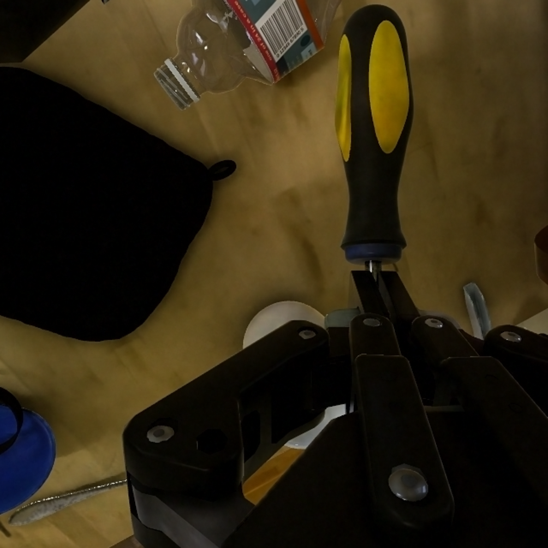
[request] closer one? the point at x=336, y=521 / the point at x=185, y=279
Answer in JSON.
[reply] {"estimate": "point at x=336, y=521"}
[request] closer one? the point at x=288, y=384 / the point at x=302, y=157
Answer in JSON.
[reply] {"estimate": "point at x=288, y=384"}
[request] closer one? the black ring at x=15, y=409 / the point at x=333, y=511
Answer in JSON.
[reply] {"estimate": "point at x=333, y=511"}
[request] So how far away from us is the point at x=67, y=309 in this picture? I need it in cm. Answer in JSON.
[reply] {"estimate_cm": 33.1}
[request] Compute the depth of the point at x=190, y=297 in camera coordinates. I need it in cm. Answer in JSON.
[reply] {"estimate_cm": 36.7}
